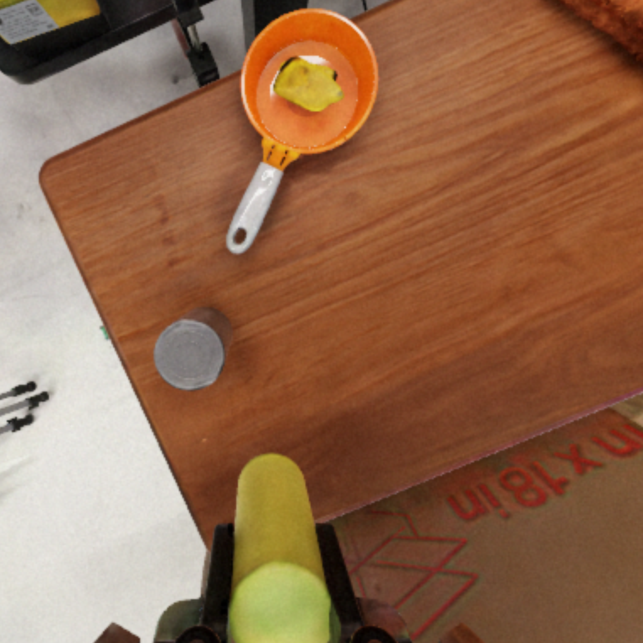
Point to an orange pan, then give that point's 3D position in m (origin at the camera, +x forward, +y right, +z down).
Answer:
(324, 130), at (0.250, -0.002, -0.144)

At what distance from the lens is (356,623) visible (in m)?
0.105

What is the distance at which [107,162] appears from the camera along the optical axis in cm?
22.8

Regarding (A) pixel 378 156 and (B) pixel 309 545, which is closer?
(B) pixel 309 545

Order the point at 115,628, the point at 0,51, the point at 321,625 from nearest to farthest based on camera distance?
the point at 115,628 < the point at 321,625 < the point at 0,51

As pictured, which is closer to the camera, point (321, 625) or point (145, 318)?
point (321, 625)

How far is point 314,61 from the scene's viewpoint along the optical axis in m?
0.235

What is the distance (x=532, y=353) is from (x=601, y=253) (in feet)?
0.293

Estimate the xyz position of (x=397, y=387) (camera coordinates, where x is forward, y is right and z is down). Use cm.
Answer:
(30.2, 4.9, 4.3)

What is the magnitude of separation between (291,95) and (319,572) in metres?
0.251

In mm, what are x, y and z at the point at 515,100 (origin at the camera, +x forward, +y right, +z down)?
(277, 135, -169)

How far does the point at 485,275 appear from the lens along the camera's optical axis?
0.978 ft

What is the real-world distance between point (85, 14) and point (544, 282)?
0.393 metres

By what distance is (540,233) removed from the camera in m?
0.300

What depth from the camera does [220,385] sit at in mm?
276

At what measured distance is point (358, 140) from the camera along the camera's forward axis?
10.27 inches

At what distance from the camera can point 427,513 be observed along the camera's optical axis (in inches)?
13.20

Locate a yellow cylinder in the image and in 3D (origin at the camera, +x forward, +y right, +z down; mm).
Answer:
(274, 498), at (136, -21, 60)

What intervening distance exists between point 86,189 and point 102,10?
0.442ft
